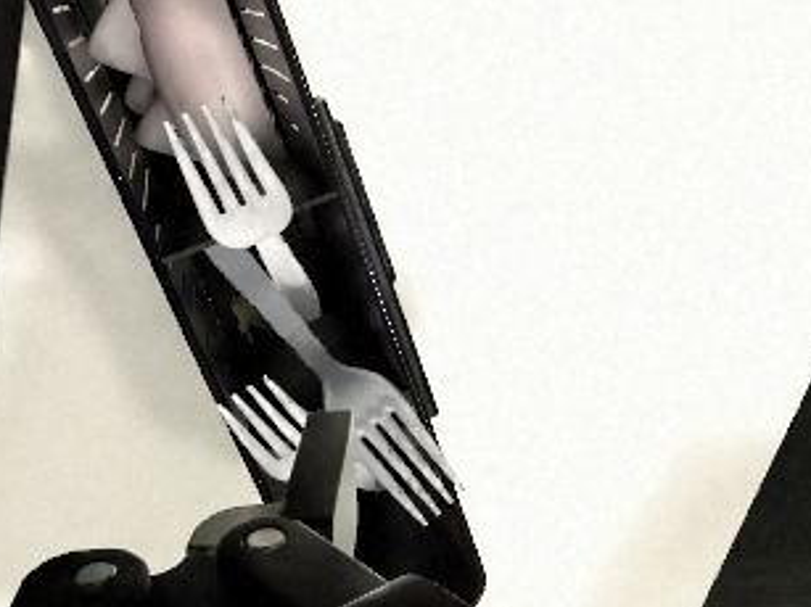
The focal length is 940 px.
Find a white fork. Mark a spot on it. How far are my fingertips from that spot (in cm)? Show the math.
Where the fingertips would meet: pixel (596, 424), depth ≈ 16.9 cm
White fork: pixel (260, 225), depth ≈ 27.9 cm
Forward = object depth − fingertip depth = 27.9 − 16.9 = 11.0 cm
Right of the fingertips ≈ -7.7 cm
Down from the fingertips ≈ -4.8 cm
Total distance = √(forward² + right² + down²) = √(11.0² + (-7.7)² + (-4.8)²) = 14.3 cm
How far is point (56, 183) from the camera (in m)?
0.369
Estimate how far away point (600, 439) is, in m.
0.481
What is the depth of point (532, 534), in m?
0.489
